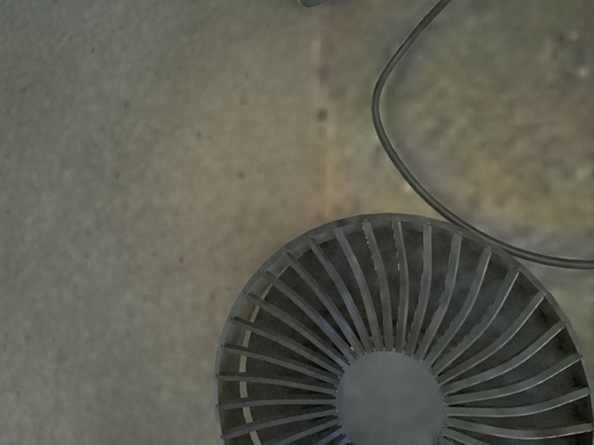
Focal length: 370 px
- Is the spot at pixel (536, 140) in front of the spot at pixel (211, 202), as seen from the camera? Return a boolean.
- true
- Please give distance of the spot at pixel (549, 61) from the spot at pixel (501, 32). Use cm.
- roughly 4.0 cm
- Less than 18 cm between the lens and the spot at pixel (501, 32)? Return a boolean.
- false
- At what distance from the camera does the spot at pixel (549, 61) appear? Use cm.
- roughly 26.3 cm
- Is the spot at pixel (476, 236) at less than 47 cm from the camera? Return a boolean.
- true
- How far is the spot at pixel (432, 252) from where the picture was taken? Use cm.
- roughly 22.4 cm
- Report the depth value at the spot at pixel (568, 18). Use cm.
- roughly 26.2 cm
